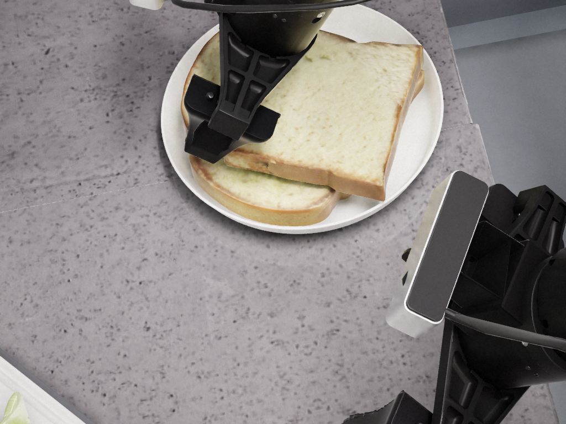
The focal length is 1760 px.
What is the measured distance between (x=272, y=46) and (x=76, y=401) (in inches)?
9.50

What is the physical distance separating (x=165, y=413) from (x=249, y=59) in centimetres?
21.4

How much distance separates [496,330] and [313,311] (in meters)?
0.314

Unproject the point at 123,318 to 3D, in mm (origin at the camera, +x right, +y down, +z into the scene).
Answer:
(-97, 65, 1072)

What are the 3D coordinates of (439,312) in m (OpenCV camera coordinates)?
(0.068, 0.044, 0.761)

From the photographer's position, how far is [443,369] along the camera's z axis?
0.816 meters

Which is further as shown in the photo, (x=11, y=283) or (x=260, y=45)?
(x=11, y=283)

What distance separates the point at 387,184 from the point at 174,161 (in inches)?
5.27

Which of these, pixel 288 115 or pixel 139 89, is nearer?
pixel 288 115

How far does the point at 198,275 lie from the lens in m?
1.083

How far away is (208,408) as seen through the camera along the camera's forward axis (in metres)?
1.034

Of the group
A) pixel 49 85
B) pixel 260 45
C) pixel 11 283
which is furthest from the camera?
pixel 49 85

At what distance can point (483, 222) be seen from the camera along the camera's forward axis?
2.591 feet

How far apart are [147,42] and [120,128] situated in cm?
7.1

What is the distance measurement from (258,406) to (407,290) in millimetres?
289

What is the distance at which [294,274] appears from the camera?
1.077 metres

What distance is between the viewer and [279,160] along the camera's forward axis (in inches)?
41.94

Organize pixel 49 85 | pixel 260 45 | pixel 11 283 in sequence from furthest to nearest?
pixel 49 85 → pixel 11 283 → pixel 260 45

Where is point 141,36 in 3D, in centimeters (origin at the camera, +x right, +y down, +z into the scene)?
(-9.5, -11.8, 118.5)

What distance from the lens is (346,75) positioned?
110.0 cm

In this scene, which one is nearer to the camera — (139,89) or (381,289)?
(381,289)

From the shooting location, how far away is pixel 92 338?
1067 mm

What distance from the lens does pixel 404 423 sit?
81.5 cm
